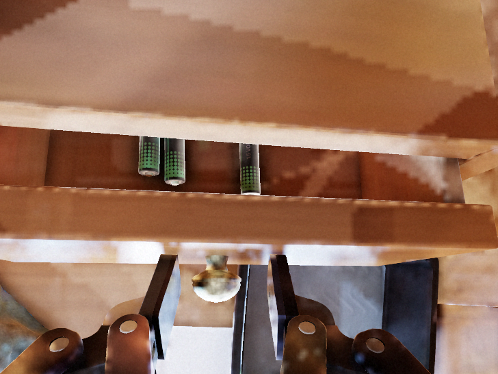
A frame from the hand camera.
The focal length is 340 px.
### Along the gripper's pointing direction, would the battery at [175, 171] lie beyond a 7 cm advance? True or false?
false

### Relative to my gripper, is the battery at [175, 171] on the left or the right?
left

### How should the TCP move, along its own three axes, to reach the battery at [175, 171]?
2.6 cm to the left, 2.8 cm up, 4.6 cm forward

